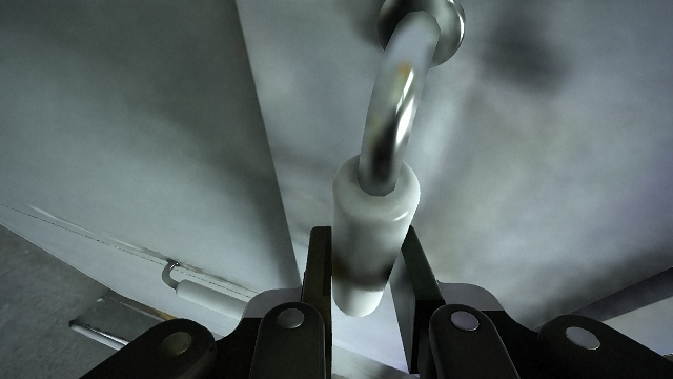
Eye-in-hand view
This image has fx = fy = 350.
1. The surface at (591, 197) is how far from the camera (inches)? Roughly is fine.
The camera is 3 in from the surface at (591, 197).
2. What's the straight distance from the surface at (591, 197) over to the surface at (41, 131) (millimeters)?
Looks like 274 mm.
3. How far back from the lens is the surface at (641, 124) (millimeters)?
About 65 mm from the camera.
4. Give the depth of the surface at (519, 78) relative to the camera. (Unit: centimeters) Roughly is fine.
The surface at (519, 78) sits about 7 cm away.
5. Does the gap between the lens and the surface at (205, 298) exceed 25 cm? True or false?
True
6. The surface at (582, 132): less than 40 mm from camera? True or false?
False
